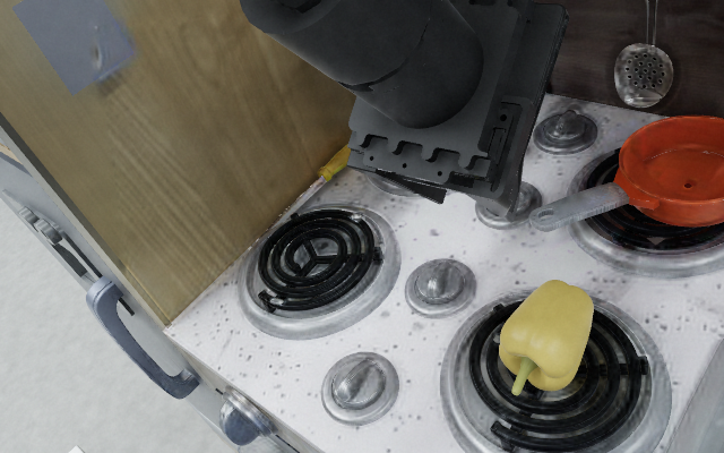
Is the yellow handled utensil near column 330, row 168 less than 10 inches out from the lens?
no
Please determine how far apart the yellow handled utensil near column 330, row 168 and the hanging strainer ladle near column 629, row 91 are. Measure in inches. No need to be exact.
10
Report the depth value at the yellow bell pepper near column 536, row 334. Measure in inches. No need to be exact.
13
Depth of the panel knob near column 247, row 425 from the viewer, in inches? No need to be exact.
19
